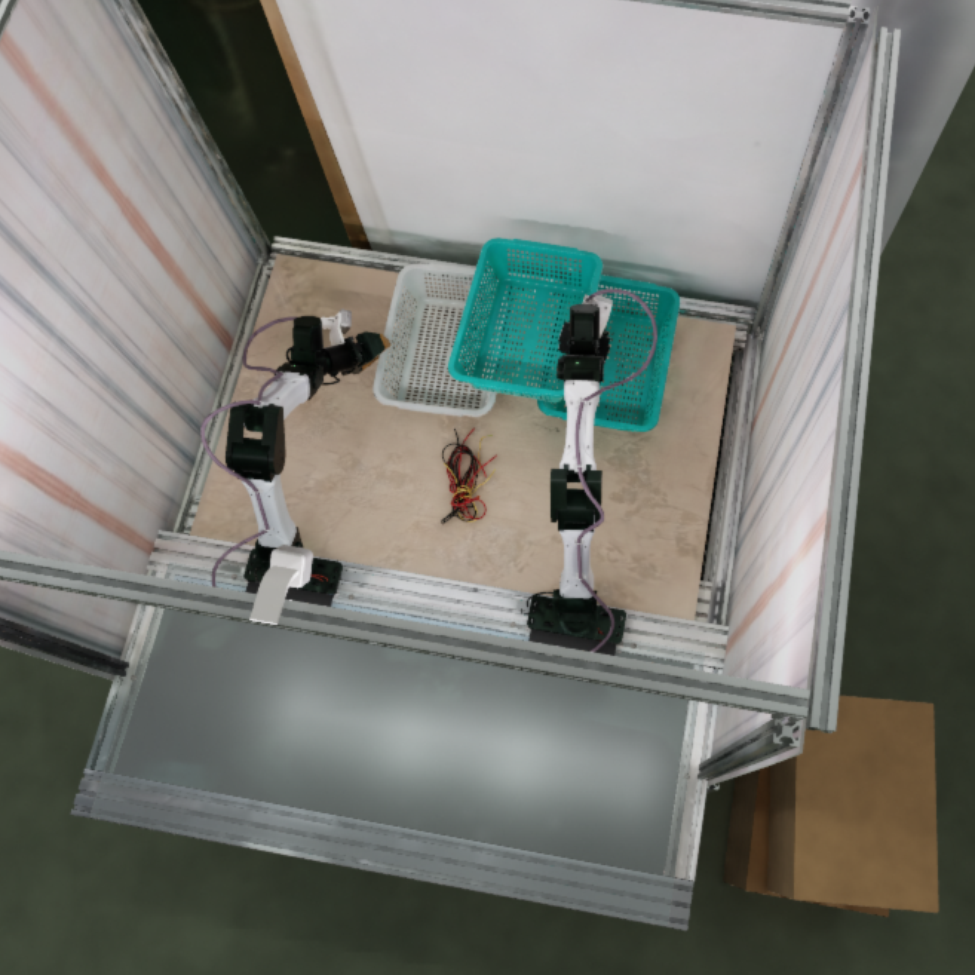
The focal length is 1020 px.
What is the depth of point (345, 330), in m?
2.18
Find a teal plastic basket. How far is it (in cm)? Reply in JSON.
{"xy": [497, 255], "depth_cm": 221.5}
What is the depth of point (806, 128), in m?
1.83
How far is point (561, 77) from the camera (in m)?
1.83
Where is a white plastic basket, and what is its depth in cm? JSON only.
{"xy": [405, 276], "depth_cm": 229.7}
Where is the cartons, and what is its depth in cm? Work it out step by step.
Position in the image: (828, 831)
Edge pixels: (829, 906), (847, 696)
Size in pixels = √((847 - 829)² + (906 - 696)²) = 211 px
Actual size ≈ 40.6 cm
Depth = focal length · actual size / size in pixels = 1020 · 40.6 / 211 = 196.3 cm
